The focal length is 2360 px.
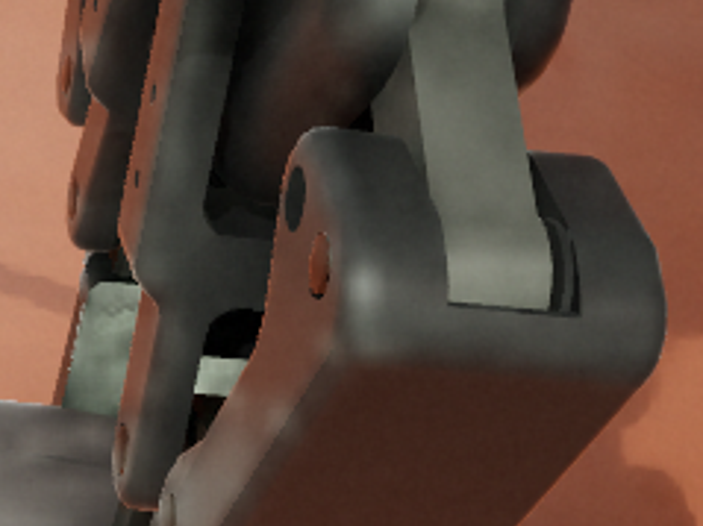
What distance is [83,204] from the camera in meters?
0.273

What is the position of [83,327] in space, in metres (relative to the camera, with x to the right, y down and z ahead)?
(-0.032, 0.008, 0.281)

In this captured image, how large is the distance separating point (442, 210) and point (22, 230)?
19.2cm

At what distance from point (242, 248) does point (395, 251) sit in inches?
1.91

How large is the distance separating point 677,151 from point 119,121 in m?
0.199

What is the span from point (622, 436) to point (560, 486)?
0.019 metres

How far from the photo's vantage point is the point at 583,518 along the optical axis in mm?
348

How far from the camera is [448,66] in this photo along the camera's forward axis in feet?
0.645

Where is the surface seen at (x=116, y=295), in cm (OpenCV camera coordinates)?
(-2.8, 0.4, 27.9)

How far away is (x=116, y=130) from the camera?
0.264 meters

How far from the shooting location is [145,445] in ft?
0.776

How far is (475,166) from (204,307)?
4.8 cm

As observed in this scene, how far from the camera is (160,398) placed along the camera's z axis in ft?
0.768

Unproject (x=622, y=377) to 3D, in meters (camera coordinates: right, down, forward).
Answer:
(0.021, 0.009, 0.189)

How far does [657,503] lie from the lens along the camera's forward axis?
0.355 m

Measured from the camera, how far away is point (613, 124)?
0.444m

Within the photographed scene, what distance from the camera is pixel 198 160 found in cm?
22.4
